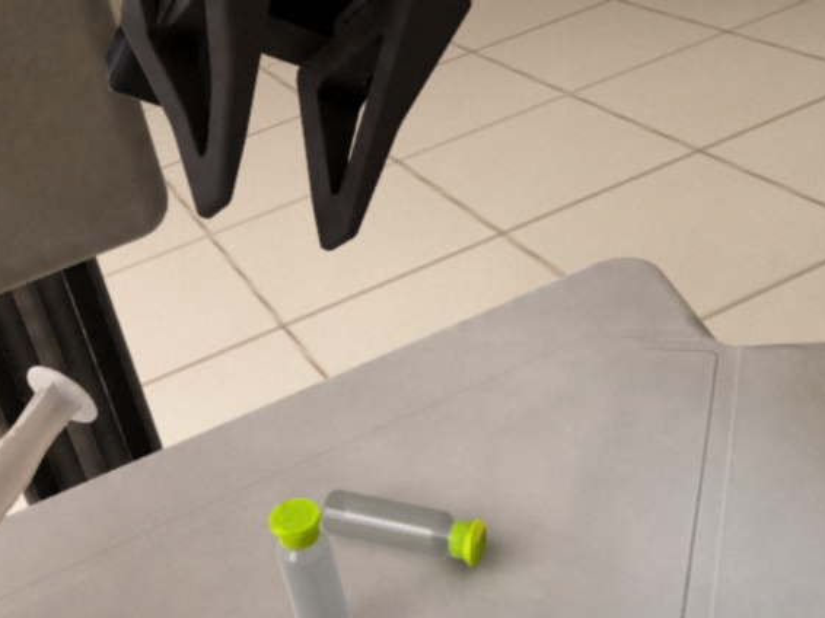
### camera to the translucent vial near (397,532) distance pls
16.5 inches.

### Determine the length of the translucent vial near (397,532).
2.3 inches.

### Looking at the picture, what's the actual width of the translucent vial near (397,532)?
0.7 inches.

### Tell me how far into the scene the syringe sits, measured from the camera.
10.7 inches.

